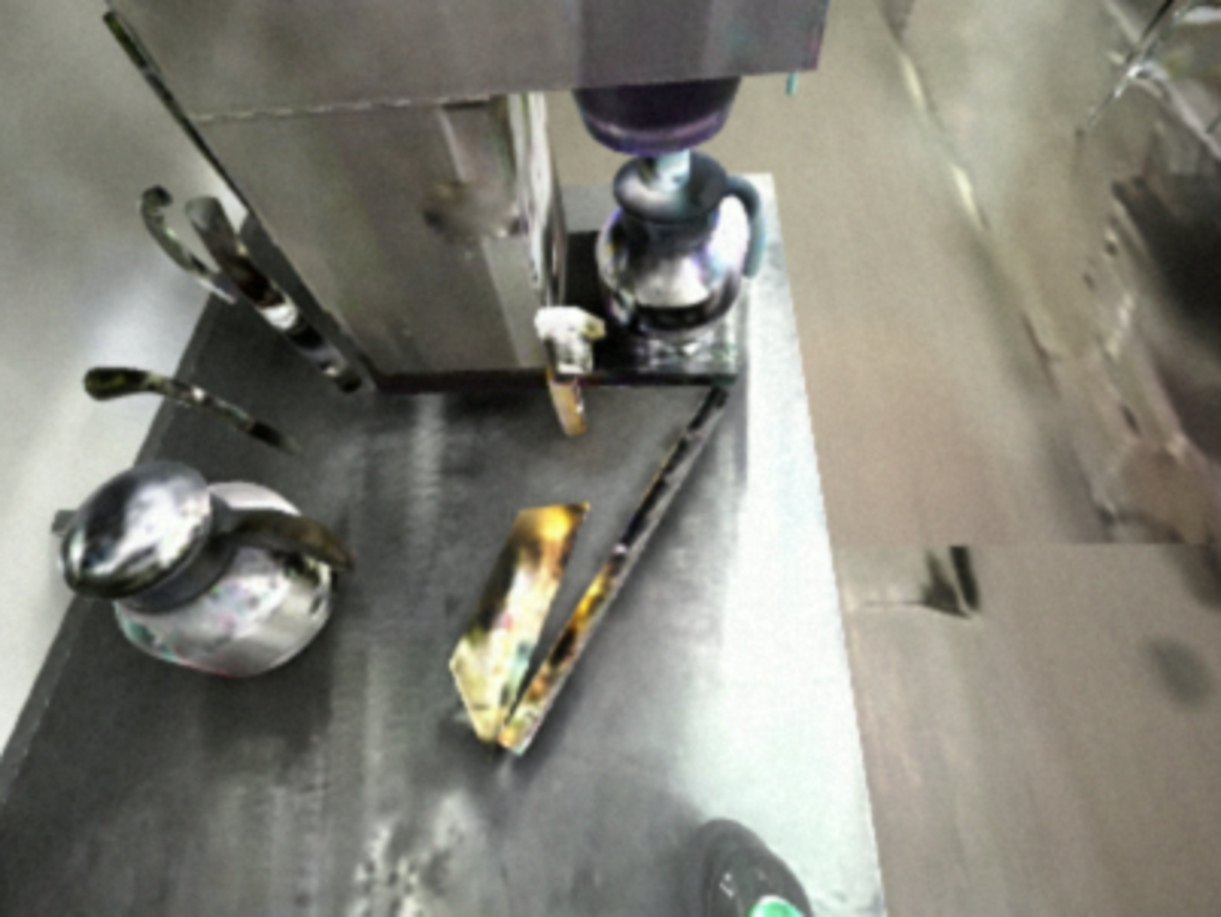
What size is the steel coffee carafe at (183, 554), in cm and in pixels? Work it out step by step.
Real size ≈ 21.9 cm
Edge pixels: (91, 493), (311, 640)
Size in pixels = √((311 - 91)² + (640 - 493)²) = 265 px
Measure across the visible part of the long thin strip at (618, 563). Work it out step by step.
Real size ≈ 40.4 cm
Edge pixels: (507, 749), (724, 389)
Size in pixels = √((724 - 507)² + (749 - 389)²) = 420 px
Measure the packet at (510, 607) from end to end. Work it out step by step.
Real size ≈ 20.0 cm
Edge pixels: (470, 713), (549, 507)
Size in pixels = √((549 - 470)² + (713 - 507)²) = 221 px
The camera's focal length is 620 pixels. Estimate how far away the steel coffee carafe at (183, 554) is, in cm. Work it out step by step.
Depth = focal length × real size / size in pixels = 620 × 21.9 / 265 = 51.2 cm
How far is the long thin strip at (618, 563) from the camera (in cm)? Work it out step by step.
Depth = focal length × real size / size in pixels = 620 × 40.4 / 420 = 59.6 cm
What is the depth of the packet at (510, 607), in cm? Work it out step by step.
Depth = focal length × real size / size in pixels = 620 × 20.0 / 221 = 56.1 cm
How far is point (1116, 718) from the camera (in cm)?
128.9
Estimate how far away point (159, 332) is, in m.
0.642
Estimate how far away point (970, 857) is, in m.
1.194
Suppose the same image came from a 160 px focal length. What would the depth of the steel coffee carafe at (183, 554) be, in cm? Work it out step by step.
Depth = focal length × real size / size in pixels = 160 × 21.9 / 265 = 13.2 cm
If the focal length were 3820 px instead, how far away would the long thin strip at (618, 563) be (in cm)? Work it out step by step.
Depth = focal length × real size / size in pixels = 3820 × 40.4 / 420 = 367.4 cm
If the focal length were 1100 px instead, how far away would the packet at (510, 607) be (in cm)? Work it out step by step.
Depth = focal length × real size / size in pixels = 1100 × 20.0 / 221 = 99.5 cm
